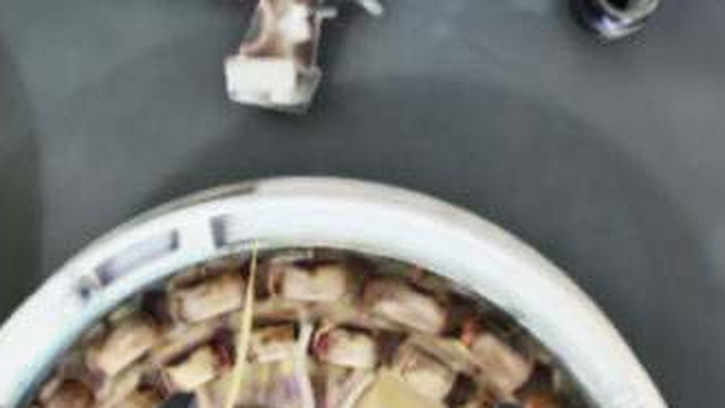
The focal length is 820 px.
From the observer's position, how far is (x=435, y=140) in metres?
0.251

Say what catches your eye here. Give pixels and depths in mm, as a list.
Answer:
- small bracket (256, 78): 224 mm

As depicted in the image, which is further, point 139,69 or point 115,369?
point 139,69

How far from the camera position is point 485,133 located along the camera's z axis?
0.251 meters

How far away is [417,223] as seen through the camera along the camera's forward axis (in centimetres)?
19.9

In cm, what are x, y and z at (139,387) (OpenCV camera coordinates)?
(-5.8, 4.8, 21.4)

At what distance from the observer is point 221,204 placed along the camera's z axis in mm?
197

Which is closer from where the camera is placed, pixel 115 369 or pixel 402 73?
pixel 115 369

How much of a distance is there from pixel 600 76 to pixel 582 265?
58mm

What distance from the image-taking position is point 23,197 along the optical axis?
25.1cm

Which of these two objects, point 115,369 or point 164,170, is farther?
point 164,170

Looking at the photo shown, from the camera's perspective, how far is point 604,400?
0.205m

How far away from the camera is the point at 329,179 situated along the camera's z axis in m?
0.215

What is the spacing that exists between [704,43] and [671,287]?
7.5 centimetres

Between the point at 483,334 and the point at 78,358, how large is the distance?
106 mm

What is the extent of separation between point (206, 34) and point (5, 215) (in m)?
0.084

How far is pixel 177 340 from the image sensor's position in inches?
8.46

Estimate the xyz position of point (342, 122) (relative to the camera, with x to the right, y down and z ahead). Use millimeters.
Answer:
(-6, -25, 250)
